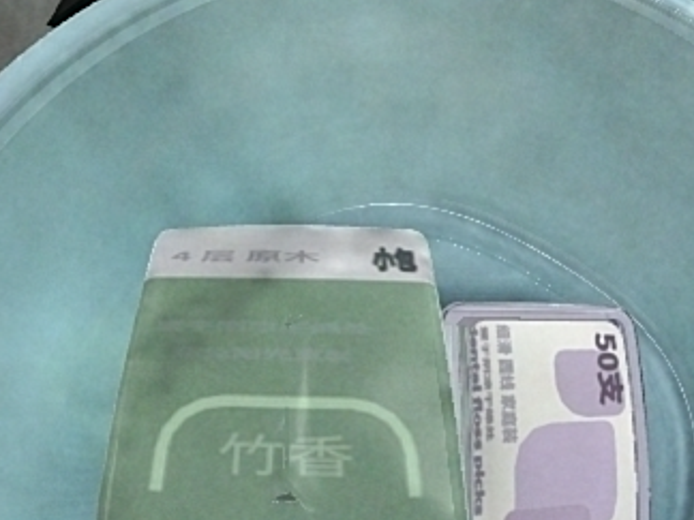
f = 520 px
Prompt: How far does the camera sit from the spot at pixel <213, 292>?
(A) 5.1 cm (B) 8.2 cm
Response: B

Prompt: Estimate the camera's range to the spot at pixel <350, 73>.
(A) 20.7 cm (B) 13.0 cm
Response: B

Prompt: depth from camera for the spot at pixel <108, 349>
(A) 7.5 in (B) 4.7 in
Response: B

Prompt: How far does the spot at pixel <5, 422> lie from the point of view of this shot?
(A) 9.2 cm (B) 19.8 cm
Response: A

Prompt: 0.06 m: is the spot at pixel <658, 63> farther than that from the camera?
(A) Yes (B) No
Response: A

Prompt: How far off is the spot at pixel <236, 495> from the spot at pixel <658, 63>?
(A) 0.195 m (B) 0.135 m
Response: B

